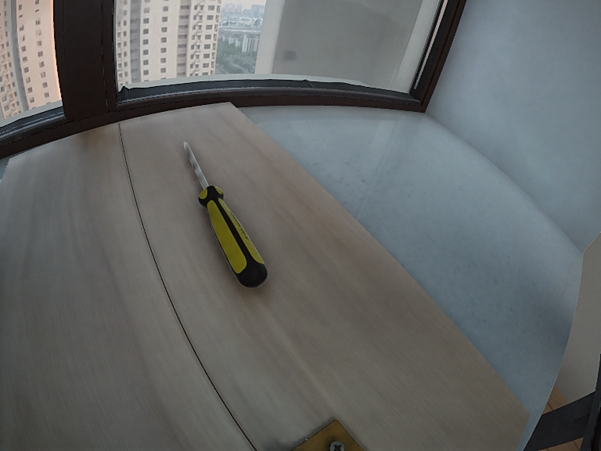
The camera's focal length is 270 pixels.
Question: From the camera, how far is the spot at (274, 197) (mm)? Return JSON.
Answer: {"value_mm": 232}

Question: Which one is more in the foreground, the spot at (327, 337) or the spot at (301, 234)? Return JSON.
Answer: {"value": "spot at (327, 337)"}

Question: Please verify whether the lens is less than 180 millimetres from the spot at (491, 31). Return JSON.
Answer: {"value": false}

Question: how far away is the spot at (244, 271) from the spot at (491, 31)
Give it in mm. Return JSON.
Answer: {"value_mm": 719}

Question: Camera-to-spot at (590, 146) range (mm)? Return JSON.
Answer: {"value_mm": 295}

